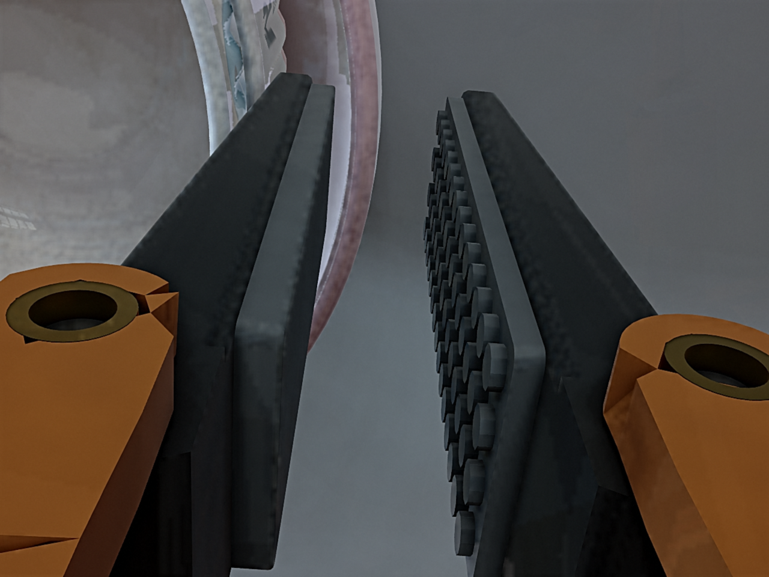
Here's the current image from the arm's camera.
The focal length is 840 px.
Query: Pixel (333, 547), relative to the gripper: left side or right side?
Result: left
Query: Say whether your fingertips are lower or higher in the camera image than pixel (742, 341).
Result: higher
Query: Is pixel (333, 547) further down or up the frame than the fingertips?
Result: down
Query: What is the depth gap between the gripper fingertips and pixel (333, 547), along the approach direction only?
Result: 9.1 cm
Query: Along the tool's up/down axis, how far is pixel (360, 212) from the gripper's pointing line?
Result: 0.9 cm down
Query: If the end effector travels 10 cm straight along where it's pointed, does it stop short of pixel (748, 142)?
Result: no
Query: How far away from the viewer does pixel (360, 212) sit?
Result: 12.0 cm
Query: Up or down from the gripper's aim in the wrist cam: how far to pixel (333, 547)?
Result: 15.4 cm down
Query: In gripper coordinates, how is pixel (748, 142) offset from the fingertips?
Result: 8.1 cm to the right, 2.0 cm down, 7.6 cm forward
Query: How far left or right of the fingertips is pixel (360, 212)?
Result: 0.3 cm to the left
